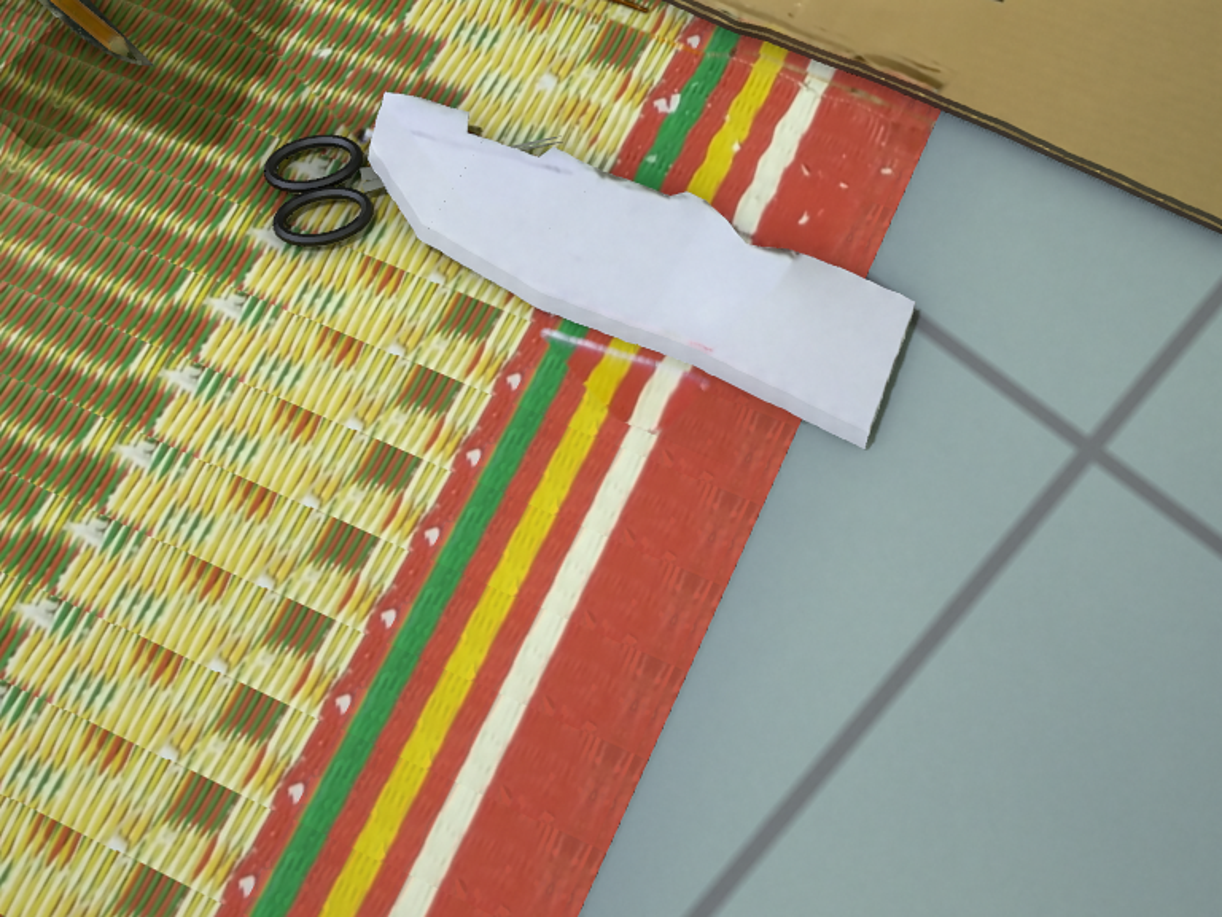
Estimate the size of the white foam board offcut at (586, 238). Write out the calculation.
Actual size ≈ 25.1 cm
Endpoints: (370, 145), (893, 370)
Apparent size = √((893 - 370)² + (370 - 145)²) = 569 px
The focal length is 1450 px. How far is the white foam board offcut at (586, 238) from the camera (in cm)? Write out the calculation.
Distance from the camera = focal length × actual size / apparent size = 1450 × 25.1 / 569 = 64.0 cm
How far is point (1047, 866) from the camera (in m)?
0.544
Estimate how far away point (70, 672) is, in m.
0.578
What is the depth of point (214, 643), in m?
0.581
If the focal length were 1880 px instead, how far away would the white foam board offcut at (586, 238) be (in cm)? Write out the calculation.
Distance from the camera = focal length × actual size / apparent size = 1880 × 25.1 / 569 = 82.9 cm
